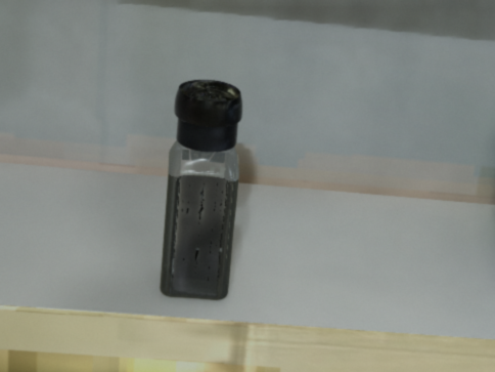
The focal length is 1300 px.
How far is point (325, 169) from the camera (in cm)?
128.0
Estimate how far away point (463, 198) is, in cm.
130.9
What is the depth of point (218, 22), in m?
1.20
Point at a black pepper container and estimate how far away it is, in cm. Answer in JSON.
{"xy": [193, 265], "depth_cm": 103.8}
